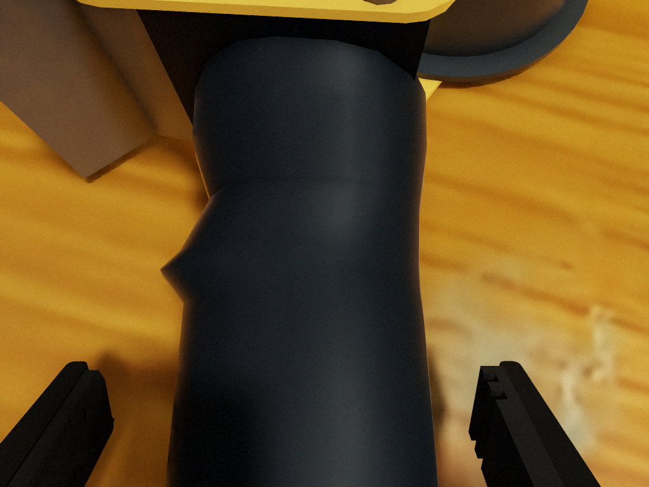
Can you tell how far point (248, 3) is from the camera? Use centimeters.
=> 6.3 cm
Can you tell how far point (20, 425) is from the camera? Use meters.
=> 0.071 m
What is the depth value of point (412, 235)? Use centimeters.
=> 7.8 cm
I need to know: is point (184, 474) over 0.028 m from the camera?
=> Yes
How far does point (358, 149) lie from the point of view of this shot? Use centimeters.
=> 7.2 cm
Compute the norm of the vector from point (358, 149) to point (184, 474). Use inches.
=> 2.1 in
